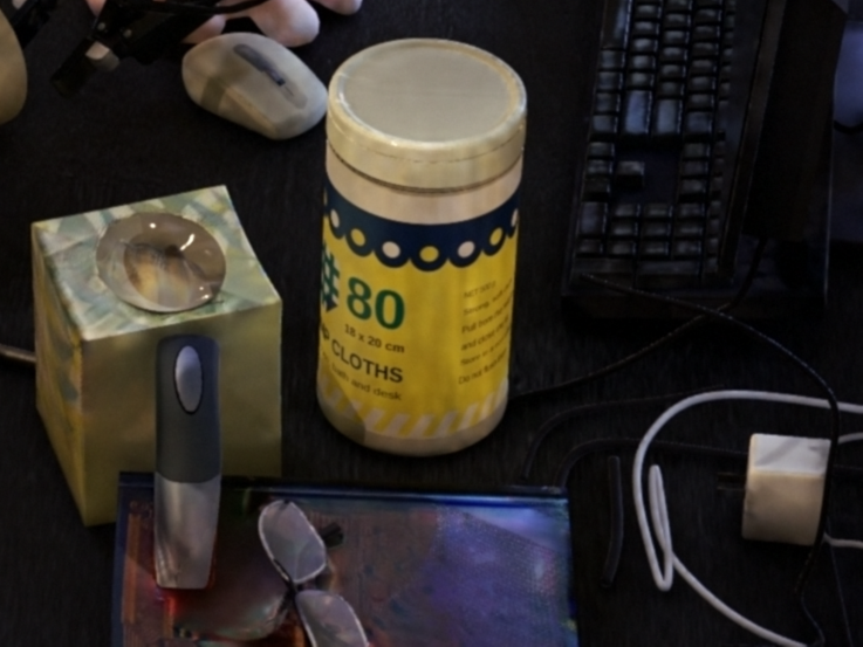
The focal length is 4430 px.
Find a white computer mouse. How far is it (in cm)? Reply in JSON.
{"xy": [250, 63], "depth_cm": 272.5}
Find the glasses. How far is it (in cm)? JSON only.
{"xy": [320, 620], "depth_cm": 225.8}
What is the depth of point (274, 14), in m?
2.78
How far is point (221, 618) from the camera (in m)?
2.28
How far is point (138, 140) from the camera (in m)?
2.71
